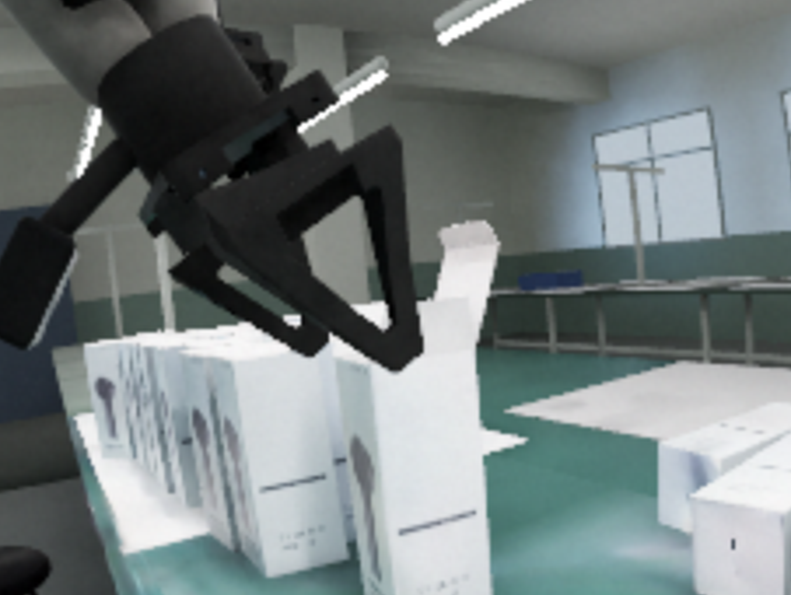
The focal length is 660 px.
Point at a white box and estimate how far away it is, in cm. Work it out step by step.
Pixel: (418, 533)
Endpoints: (343, 430), (478, 432)
Size in the image = √((478 − 343)² + (432 − 430)²) = 135 px
True size ≈ 8.7 cm
Depth = focal length × true size / size in the image = 660 × 8.7 / 135 = 42.5 cm
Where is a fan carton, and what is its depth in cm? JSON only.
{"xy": [113, 397], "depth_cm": 91.3}
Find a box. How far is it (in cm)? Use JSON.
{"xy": [754, 544], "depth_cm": 35.3}
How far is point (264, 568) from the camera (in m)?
0.500
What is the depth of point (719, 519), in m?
0.374
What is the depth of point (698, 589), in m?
0.391
